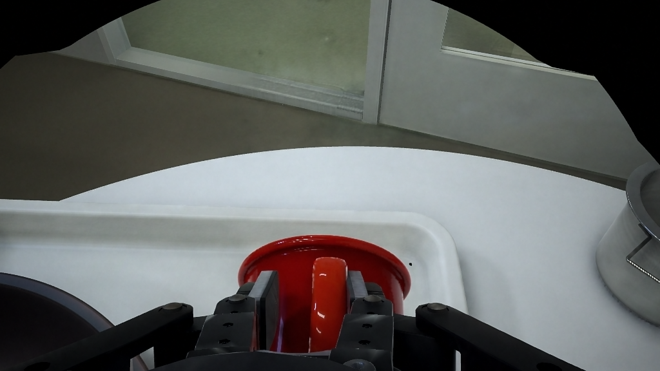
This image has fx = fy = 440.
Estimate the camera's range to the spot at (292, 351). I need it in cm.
The camera is 17.4 centimetres from the spot at (292, 351).

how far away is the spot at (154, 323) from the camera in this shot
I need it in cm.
Around 12.0 centimetres.

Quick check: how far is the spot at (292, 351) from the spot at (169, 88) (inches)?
Around 70.4 inches.

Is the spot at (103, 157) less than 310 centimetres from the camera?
yep

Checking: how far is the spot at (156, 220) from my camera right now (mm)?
301 millimetres, roughly.

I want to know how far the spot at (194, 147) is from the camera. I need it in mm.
The camera is 1522 millimetres from the spot at (194, 147).

